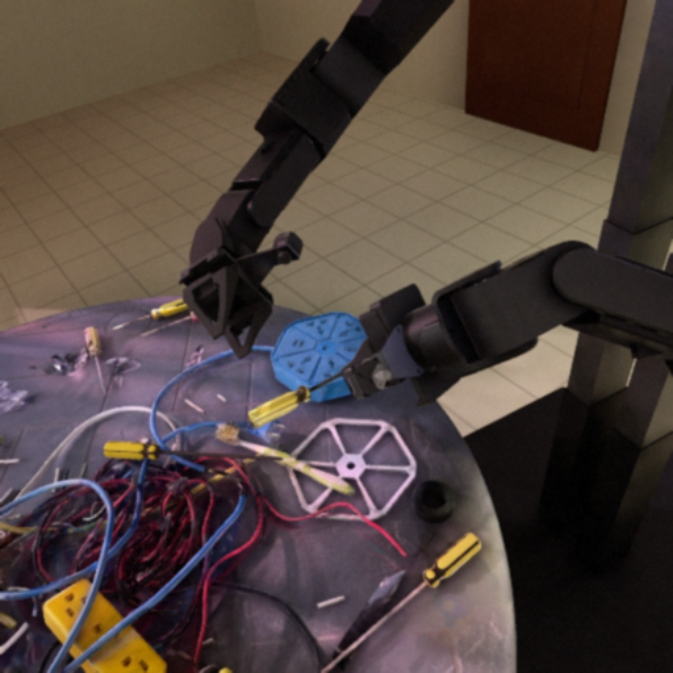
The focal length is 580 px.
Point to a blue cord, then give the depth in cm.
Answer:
[97, 576], 52.3 cm

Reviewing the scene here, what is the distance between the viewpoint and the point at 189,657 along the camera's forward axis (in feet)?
1.720

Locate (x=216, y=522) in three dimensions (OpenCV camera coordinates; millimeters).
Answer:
(-131, 202, 632)

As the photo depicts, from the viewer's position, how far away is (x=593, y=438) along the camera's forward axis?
93.7cm

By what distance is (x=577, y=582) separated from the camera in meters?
1.023

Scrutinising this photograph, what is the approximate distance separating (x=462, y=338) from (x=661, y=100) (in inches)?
13.69

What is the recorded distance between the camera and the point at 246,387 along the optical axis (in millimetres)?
788

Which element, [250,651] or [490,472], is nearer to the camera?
[250,651]

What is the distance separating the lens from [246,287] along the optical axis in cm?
67.2

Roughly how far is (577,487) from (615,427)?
0.227 m

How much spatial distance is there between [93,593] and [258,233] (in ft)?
1.480

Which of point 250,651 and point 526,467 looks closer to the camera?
point 250,651

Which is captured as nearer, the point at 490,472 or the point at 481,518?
the point at 481,518

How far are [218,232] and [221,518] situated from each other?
333 mm

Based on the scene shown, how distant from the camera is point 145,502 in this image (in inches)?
25.59

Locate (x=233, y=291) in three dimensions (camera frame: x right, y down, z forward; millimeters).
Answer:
(-114, -50, 642)

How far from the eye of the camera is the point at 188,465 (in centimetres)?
66.8

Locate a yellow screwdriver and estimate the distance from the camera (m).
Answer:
(293, 397), 0.571 m

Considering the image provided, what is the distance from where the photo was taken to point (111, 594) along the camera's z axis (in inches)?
21.63
